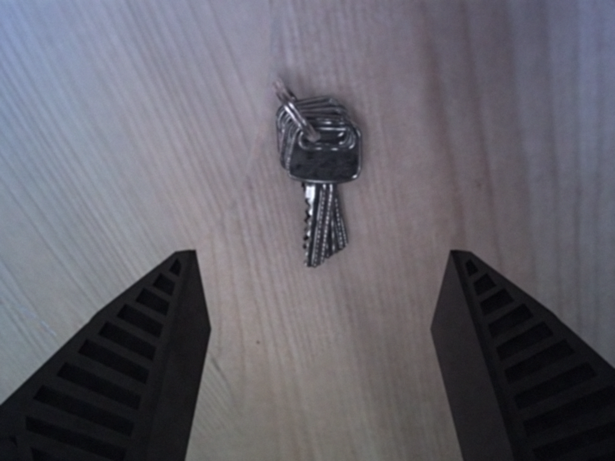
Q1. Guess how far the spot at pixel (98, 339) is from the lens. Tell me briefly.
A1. 92 mm, roughly.

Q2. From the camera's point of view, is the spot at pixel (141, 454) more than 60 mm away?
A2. yes

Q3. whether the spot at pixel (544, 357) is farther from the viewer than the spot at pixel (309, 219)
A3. no

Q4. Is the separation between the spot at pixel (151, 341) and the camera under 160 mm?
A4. yes

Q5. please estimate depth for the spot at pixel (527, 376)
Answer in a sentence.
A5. The depth is 87 mm.

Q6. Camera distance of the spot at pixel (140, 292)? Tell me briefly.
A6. 100 mm, roughly.

